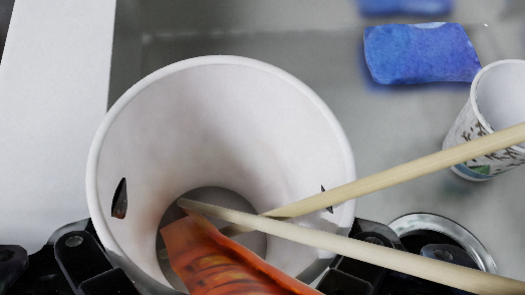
- How long is the blue sponge please, in mm?
- 122 millimeters
